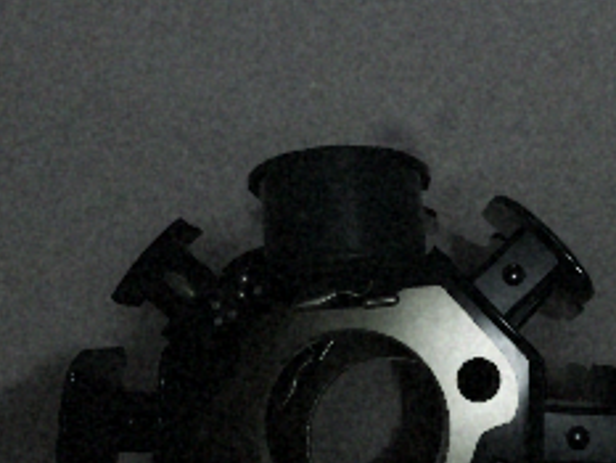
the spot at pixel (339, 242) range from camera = 12 cm
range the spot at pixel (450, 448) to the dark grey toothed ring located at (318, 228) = 4 cm
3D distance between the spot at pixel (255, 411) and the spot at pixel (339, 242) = 3 cm
